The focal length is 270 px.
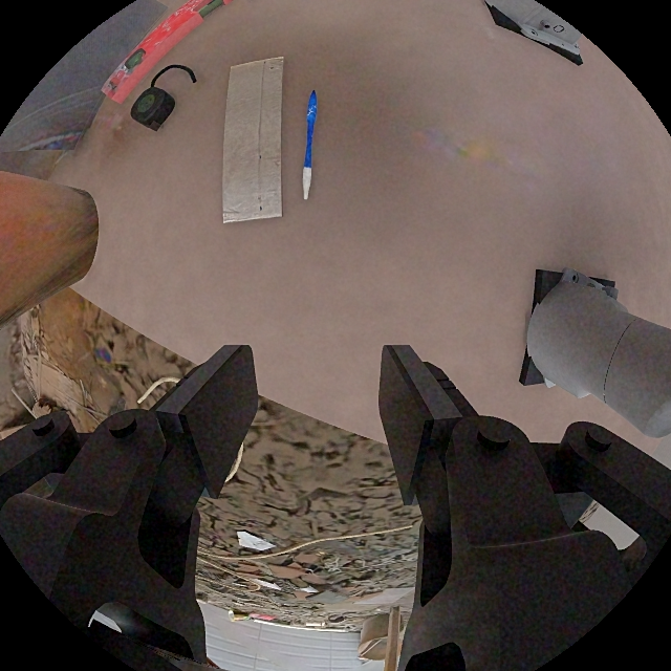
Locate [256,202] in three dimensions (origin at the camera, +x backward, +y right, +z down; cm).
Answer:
(-26.9, -8.9, -15.0)

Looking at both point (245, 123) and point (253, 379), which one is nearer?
point (253, 379)

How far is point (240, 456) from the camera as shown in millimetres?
374

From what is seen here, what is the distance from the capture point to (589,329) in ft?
0.682

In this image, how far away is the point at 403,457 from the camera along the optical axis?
0.049m

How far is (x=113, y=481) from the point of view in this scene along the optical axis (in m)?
0.021

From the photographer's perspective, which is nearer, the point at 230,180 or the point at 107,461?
the point at 107,461

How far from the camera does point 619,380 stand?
0.157 meters

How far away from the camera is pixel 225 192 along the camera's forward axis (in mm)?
264

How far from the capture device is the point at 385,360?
7.0cm

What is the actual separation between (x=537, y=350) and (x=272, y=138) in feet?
1.413

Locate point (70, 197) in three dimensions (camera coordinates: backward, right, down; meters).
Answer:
(-0.206, -0.369, -0.192)

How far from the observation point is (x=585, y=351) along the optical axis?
0.209 meters

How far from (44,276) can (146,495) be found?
39.1 cm

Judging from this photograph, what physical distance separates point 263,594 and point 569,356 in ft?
3.583

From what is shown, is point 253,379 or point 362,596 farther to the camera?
point 362,596
